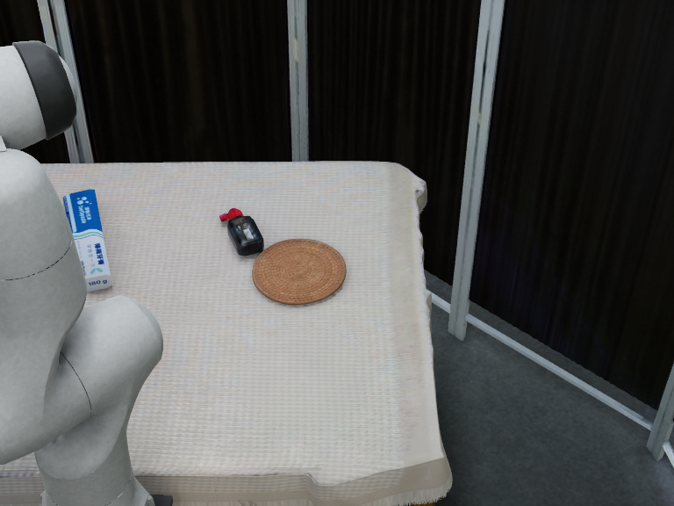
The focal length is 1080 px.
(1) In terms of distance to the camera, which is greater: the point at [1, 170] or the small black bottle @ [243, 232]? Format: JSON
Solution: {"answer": "small black bottle @ [243, 232]"}
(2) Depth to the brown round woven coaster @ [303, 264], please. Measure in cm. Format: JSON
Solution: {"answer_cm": 186}
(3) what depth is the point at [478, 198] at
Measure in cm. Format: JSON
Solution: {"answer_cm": 240}
